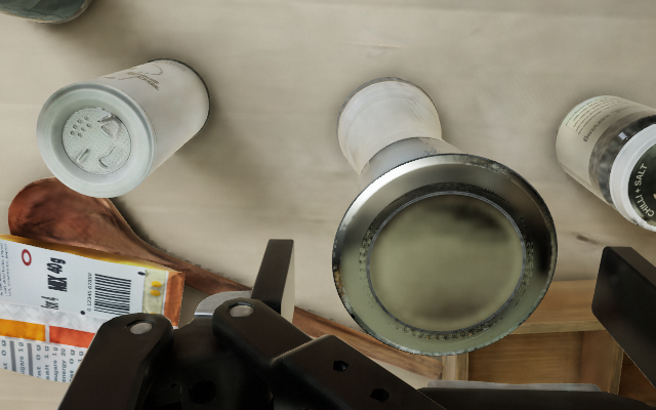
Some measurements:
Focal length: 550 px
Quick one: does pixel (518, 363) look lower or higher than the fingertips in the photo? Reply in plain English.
In the photo, pixel (518, 363) appears lower than the fingertips.
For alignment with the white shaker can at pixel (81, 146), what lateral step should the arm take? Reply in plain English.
The arm's lateral step to align the jaws with the white shaker can at pixel (81, 146) is 0.139 m left.
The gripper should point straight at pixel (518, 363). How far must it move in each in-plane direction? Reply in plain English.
Before approaching pixel (518, 363), the arm must first move 0.098 m right and 0.163 m down.
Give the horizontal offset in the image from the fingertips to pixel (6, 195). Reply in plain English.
The side offset from the fingertips to pixel (6, 195) works out to 0.246 m left.
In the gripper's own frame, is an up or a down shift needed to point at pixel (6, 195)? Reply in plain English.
To aim directly at pixel (6, 195), the end effector must shift, in its own frame, down.
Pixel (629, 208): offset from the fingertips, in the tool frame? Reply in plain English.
Using the gripper's own axes, the move from the fingertips to pixel (629, 208) is 0.110 m right, 0.019 m down and 0.095 m forward.
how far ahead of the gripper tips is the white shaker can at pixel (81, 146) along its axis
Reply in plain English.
The fingertips would come level with the white shaker can at pixel (81, 146) after a forward move of 0.072 m.
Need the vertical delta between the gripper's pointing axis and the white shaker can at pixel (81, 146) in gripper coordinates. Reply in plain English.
The up/down offset of the white shaker can at pixel (81, 146) from the tool axis, in the tool frame, is 0.016 m up.
